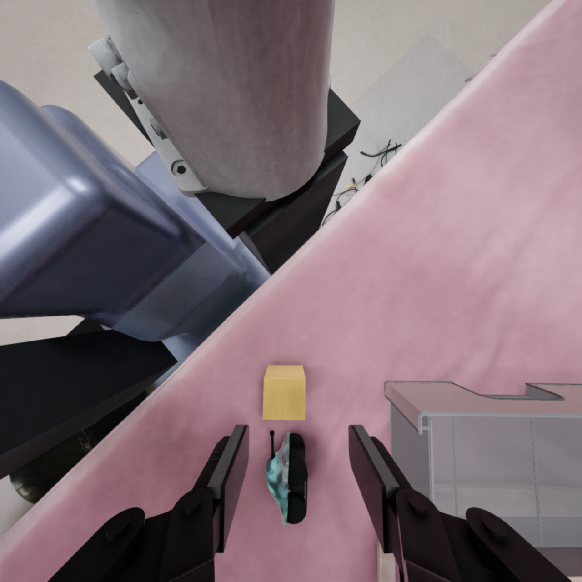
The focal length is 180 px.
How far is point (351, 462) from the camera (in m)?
0.099
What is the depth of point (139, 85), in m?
0.097
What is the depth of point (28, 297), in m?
0.208
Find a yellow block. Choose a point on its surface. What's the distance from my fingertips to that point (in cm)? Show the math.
Where the fingertips would meet: pixel (299, 444), depth ≈ 10.0 cm
Yellow block: pixel (280, 388), depth ≈ 14.9 cm
Forward = object depth - fingertip depth = 14.9 - 10.0 = 4.9 cm
Right of the fingertips ≈ -1.3 cm
Down from the fingertips ≈ -0.4 cm
Total distance = √(forward² + right² + down²) = √(4.9² + (-1.3)² + (-0.4)²) = 5.1 cm
